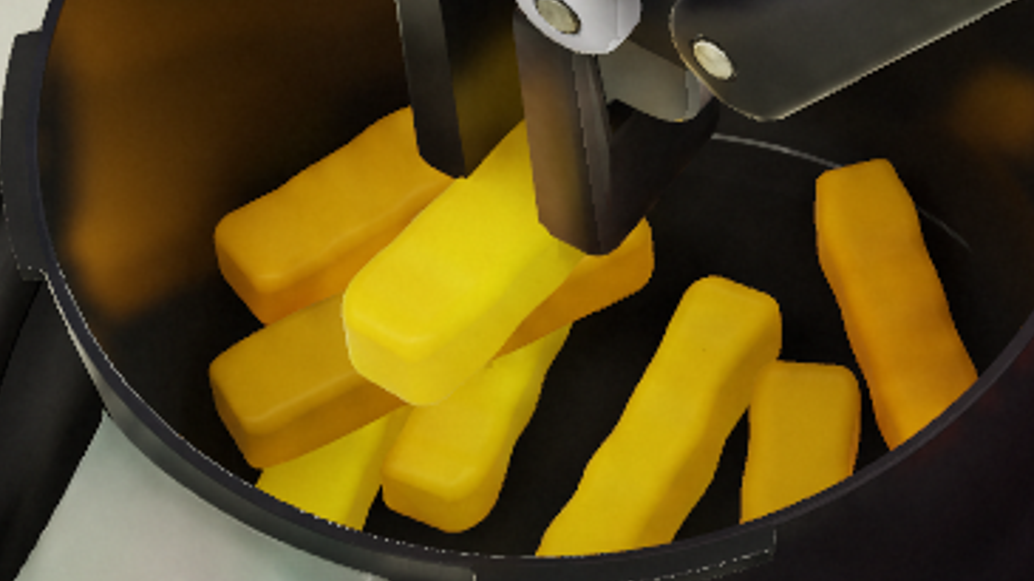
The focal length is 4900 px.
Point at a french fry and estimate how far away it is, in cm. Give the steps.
Location: (876, 324)
Opposite edges: (841, 316), (939, 281)
Apparent size = √((939 - 841)² + (316 - 281)²) = 104 px
Real size ≈ 1.3 cm
Distance = focal length × real size / apparent size = 4900 × 1.3 / 104 = 61.2 cm
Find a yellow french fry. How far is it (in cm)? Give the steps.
Location: (471, 259)
Opposite edges: (415, 218), (517, 325)
Apparent size = √((517 - 415)² + (325 - 218)²) = 148 px
Real size ≈ 1.4 cm
Distance = focal length × real size / apparent size = 4900 × 1.4 / 148 = 46.4 cm
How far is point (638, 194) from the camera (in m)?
0.47
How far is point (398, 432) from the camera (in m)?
0.57
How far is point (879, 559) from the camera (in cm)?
49.3
